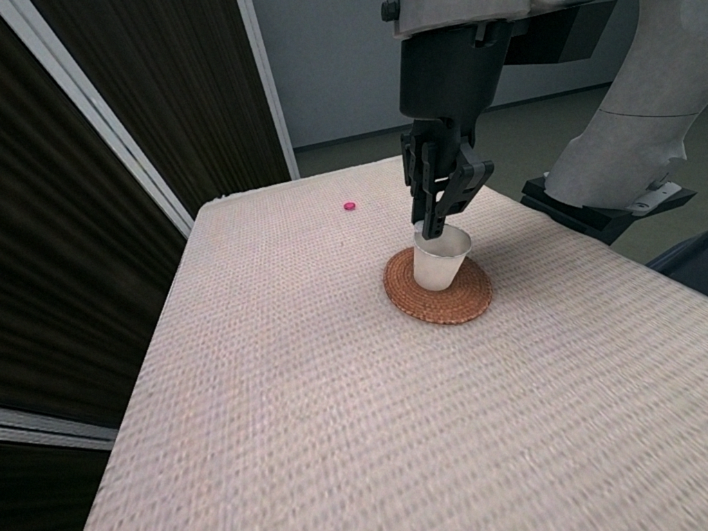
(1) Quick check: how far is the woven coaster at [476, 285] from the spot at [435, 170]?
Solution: Best guess: 19.2 cm.
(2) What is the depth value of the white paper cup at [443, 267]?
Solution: About 26.7 cm from the camera.
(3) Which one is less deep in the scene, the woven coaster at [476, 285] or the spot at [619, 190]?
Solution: The woven coaster at [476, 285] is closer.
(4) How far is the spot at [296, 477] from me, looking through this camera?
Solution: 18.9 cm, roughly.
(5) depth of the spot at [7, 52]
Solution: 35.4 cm or so.
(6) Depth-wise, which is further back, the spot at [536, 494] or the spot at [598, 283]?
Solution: The spot at [598, 283] is more distant.
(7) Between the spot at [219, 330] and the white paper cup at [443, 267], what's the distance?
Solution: 32.3 cm or so.
